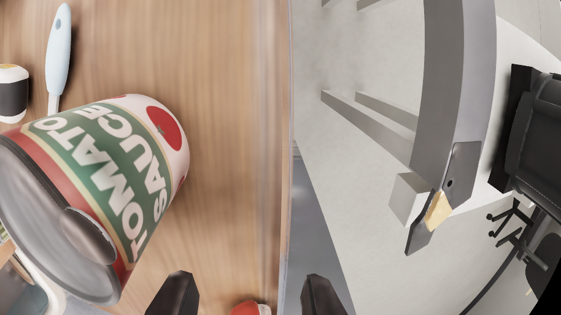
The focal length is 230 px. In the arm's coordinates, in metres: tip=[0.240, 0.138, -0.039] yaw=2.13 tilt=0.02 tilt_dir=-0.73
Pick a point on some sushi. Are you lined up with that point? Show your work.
Sushi: at (9, 108)
Going straight down, the gripper lands at: (251, 242)
Error right in the image ≈ -0.147 m
Error up in the image ≈ 0.091 m
Image right, in the arm's axes = (cos(yaw), sin(yaw)) = (cos(2.13), sin(2.13)) = (-0.531, 0.848)
Image up, in the arm's axes = (-sin(yaw), cos(yaw)) = (-0.848, -0.531)
Move = error right × image right + error up × image up = -0.147 × (-0.531, 0.848) + 0.091 × (-0.848, -0.531) = (0.001, -0.173) m
Goal = tip + move = (0.240, 0.138) + (0.001, -0.173) = (0.241, -0.035) m
Distance to move = √(0.001² + (-0.173)²) = 0.173 m
Lined up (within 0.02 m)? 0.173 ≥ 0.02, so no
